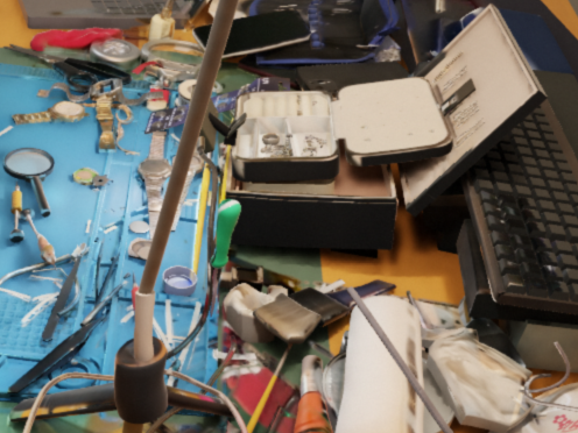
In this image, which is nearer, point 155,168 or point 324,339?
point 324,339

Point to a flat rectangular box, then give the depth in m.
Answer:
[483,86], 0.824 m

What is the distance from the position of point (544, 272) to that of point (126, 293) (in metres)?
0.37

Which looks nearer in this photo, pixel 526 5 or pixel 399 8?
pixel 526 5

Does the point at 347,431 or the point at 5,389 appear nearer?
the point at 347,431

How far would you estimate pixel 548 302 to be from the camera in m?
0.67

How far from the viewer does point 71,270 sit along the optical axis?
750mm

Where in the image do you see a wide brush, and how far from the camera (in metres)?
[311, 303], 0.749 metres

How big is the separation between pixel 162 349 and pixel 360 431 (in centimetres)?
15.2

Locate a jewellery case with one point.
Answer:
(361, 114)

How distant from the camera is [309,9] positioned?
1.22 m

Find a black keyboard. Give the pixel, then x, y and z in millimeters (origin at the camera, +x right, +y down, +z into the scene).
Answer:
(516,187), at (218, -27, 784)

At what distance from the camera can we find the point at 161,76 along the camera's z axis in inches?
41.68

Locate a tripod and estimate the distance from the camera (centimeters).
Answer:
[132, 394], 53.5 centimeters

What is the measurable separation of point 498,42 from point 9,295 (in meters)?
0.54

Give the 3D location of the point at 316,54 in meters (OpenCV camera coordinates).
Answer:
(0.039, -0.228, 1.162)

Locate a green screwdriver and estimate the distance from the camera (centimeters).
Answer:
[228, 215], 64.4 centimeters

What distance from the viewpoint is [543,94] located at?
0.73 metres

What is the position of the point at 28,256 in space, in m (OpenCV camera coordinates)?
(-0.241, 0.037, 0.773)

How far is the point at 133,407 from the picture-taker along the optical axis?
54.1cm

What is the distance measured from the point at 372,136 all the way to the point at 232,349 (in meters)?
0.26

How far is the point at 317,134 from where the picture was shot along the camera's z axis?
87.9 centimetres

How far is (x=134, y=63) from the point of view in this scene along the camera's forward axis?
109.0 cm
